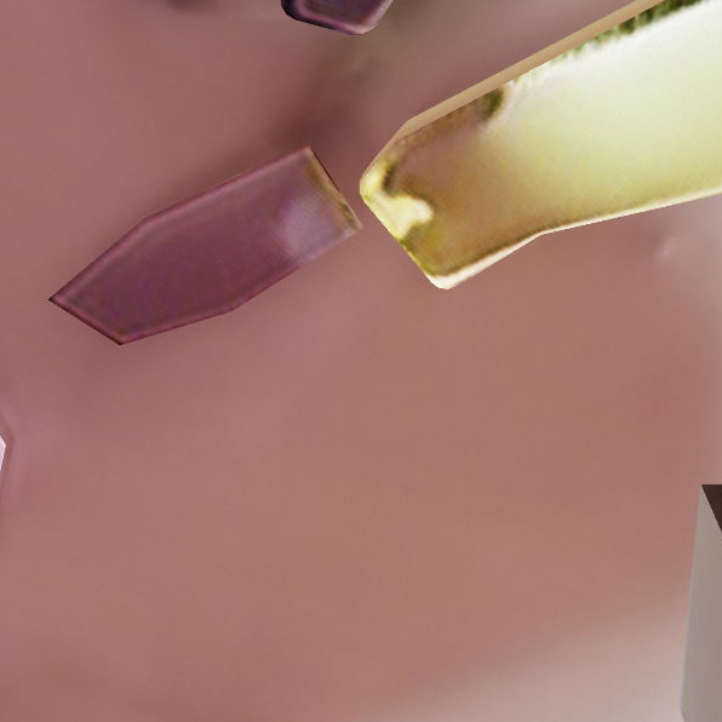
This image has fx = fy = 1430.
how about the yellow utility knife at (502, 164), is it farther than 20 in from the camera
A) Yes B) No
B
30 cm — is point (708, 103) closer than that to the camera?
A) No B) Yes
B
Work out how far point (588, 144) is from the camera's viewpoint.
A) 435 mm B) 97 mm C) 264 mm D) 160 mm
C
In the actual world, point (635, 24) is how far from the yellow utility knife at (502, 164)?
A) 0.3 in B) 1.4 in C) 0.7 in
B
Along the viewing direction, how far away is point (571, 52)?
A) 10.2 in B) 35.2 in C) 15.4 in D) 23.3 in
A
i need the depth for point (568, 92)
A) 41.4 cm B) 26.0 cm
B
